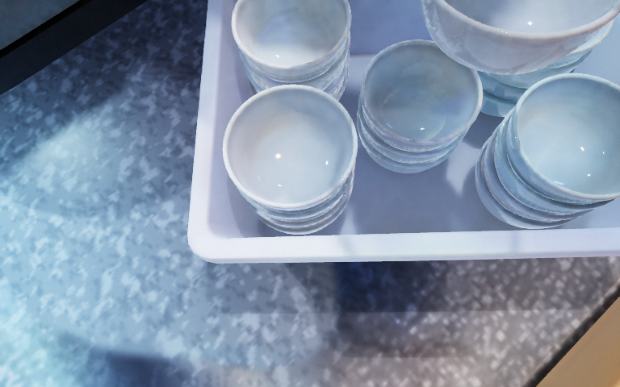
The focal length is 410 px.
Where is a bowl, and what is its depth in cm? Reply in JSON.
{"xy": [295, 162], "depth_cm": 38.4}
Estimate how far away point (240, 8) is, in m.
0.394
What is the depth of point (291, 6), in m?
0.426
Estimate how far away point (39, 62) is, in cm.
48.6
